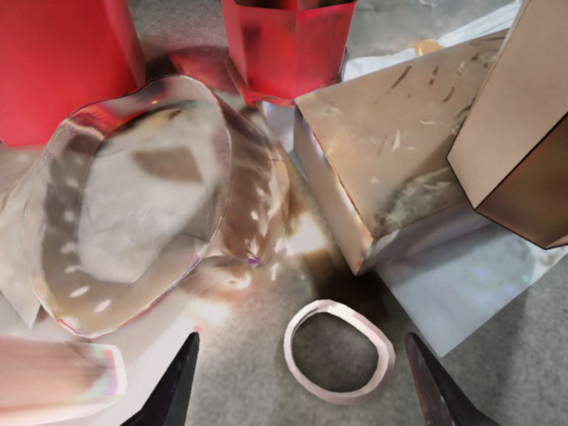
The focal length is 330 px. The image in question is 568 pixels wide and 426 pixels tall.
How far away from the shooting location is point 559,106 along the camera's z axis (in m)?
0.18

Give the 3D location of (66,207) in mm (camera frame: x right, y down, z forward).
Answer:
(-238, -6, 359)

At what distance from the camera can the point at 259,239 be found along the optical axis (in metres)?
0.34

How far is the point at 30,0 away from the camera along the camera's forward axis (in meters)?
0.28

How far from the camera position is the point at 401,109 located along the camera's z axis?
333 millimetres

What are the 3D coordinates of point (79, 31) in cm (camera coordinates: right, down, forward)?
(-20.6, -18.3, 32.9)

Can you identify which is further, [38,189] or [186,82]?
[186,82]

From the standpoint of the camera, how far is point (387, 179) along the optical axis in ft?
0.99

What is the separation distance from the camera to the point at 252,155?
1.183ft

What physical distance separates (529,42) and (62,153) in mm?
416

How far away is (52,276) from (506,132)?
0.39 meters

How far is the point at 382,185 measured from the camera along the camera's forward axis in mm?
298

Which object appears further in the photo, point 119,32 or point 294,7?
point 119,32

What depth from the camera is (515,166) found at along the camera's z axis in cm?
22.4

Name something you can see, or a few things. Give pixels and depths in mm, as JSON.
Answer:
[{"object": "large brown block", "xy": [410, 126], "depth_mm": 325}, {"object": "wide brown ring", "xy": [248, 205], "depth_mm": 334}]

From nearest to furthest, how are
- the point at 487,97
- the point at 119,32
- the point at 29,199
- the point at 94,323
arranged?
the point at 487,97
the point at 94,323
the point at 29,199
the point at 119,32

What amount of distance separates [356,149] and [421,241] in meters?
0.12

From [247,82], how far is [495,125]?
0.30 metres
